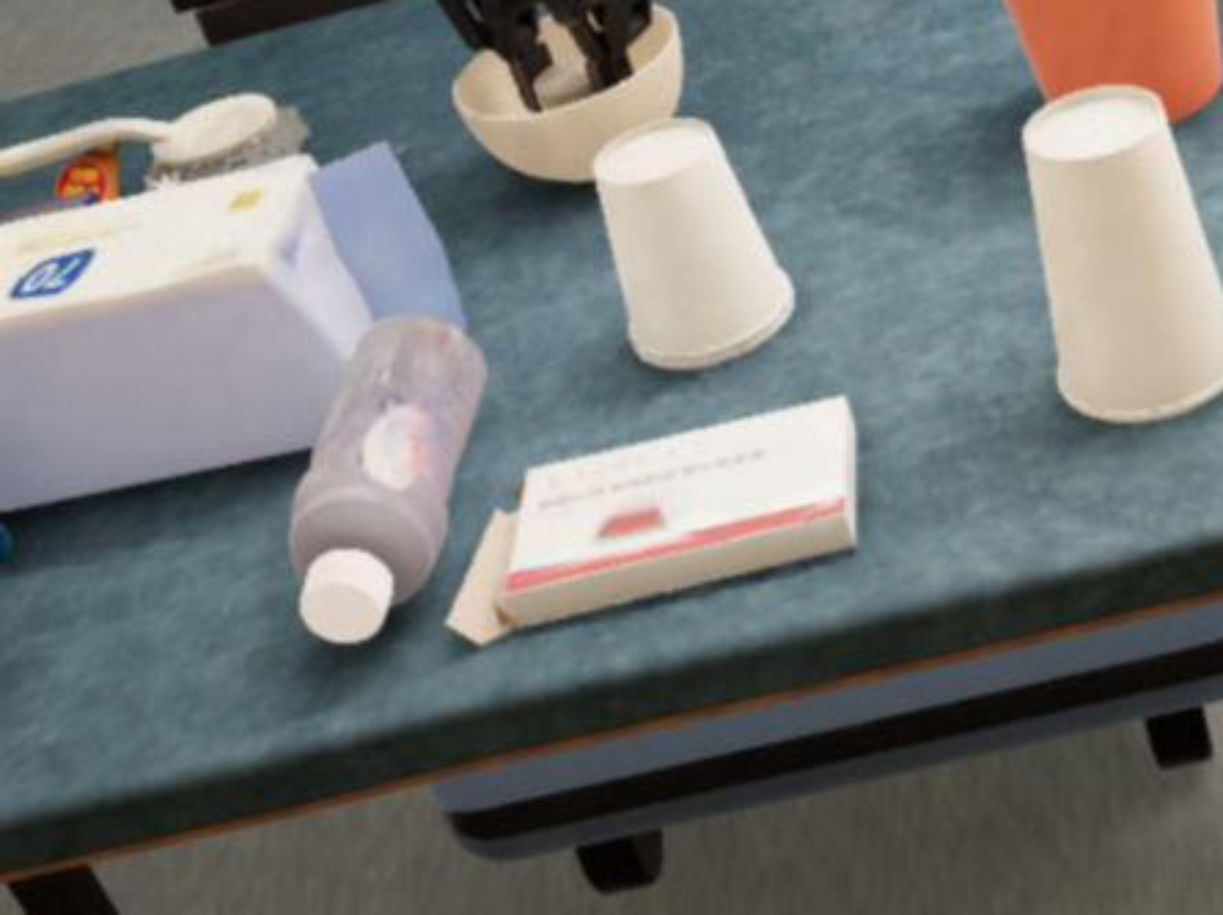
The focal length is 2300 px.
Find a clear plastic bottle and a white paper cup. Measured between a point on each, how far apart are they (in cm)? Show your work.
Clear plastic bottle: at (405, 388), depth ~ 93.8 cm
White paper cup: at (1108, 317), depth ~ 86.2 cm
Offset in the image plane ~ 28.1 cm
Depth offset = 93.8 - 86.2 = 7.6 cm
Total distance = sqrt(offset in the image plane**2 + depth offset**2) = sqrt(28.1**2 + 7.6**2) = 29.1 cm
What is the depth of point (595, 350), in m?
1.032
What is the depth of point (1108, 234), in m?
0.845
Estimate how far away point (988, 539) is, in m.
0.844
